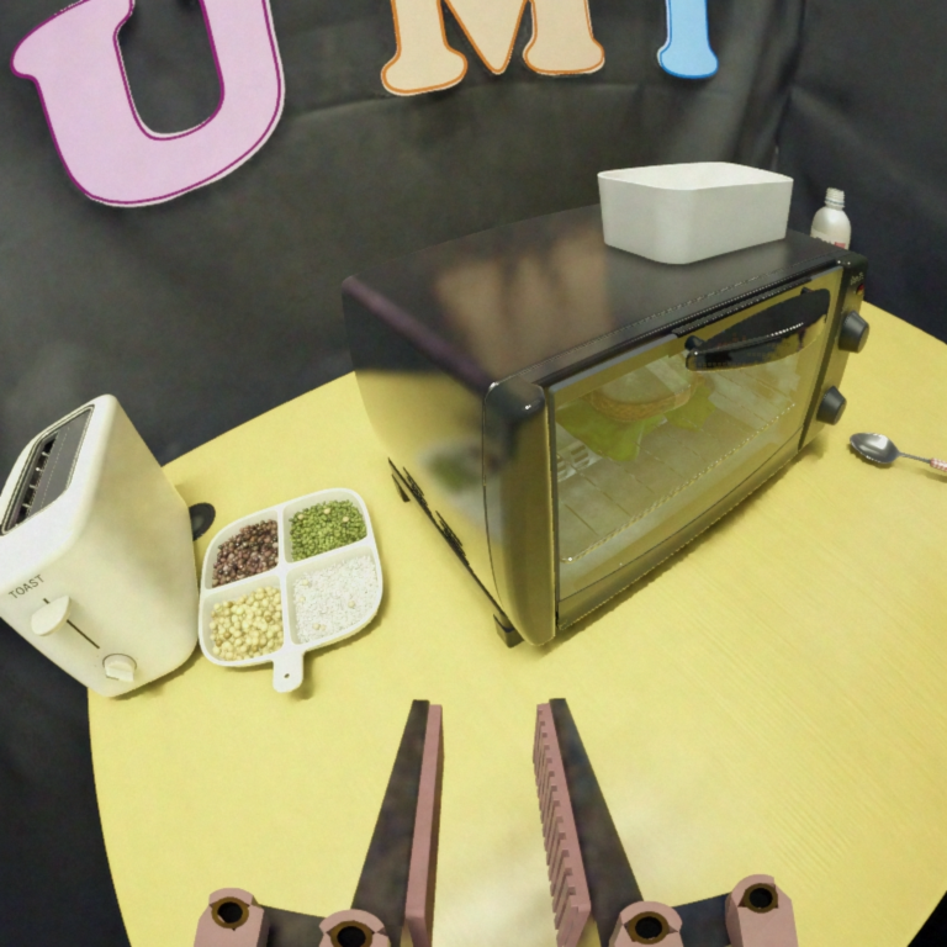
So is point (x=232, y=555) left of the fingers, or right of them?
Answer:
left
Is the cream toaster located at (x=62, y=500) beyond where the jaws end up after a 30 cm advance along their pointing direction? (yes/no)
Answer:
no
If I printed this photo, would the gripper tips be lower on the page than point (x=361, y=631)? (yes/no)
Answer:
yes
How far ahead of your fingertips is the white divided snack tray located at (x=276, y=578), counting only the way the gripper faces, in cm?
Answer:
about 25.4 cm
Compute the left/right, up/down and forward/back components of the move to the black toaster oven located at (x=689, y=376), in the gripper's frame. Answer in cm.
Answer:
right: 10.2 cm, up: 8.5 cm and forward: 13.4 cm
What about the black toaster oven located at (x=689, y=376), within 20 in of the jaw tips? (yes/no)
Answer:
yes
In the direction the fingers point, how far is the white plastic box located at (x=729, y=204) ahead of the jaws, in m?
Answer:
about 0.179 m
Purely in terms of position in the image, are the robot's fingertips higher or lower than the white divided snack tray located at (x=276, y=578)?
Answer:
lower
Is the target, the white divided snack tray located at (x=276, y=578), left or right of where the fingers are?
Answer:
left
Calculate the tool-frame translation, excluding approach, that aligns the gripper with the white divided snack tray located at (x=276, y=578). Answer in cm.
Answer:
left: 16.6 cm and down: 8.0 cm
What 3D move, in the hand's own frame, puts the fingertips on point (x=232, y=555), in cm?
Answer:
left: 22.1 cm, down: 7.3 cm and forward: 28.2 cm
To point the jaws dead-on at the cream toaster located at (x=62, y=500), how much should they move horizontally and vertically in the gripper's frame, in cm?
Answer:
left: 29.0 cm and up: 1.3 cm
